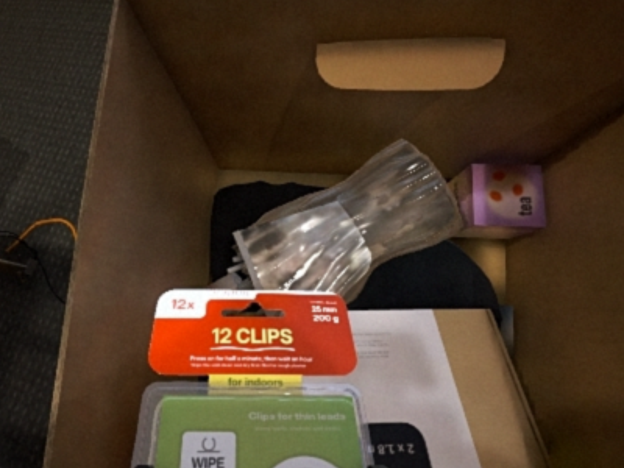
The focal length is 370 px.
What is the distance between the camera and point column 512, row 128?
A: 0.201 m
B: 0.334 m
B
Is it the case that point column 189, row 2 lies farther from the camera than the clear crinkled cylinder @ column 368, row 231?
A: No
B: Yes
A
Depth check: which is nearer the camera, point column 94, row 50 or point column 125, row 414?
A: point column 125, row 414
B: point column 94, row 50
A
